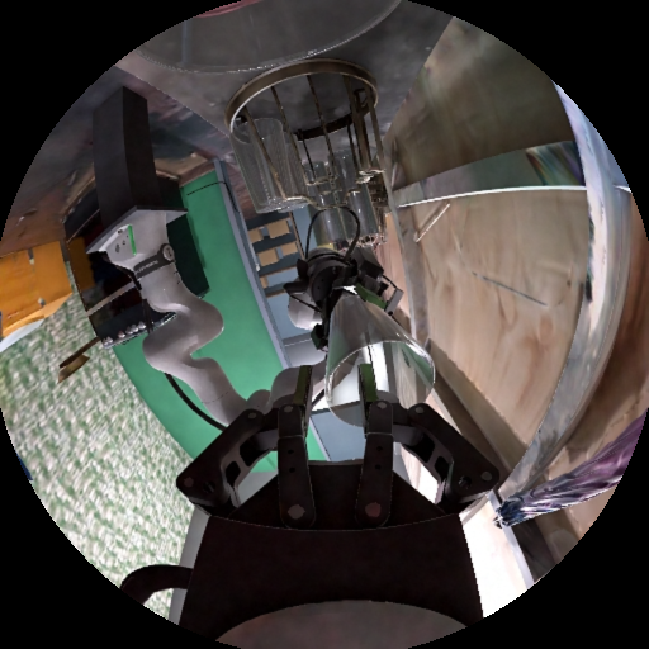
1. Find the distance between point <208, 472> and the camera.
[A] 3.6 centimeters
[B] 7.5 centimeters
B
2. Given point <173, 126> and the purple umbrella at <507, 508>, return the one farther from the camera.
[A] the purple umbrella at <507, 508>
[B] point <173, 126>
B
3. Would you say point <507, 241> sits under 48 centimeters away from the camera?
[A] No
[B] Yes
B
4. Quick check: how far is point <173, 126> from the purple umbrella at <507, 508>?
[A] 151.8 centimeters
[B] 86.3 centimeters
A
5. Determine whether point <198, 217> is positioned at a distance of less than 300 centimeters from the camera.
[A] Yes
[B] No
A
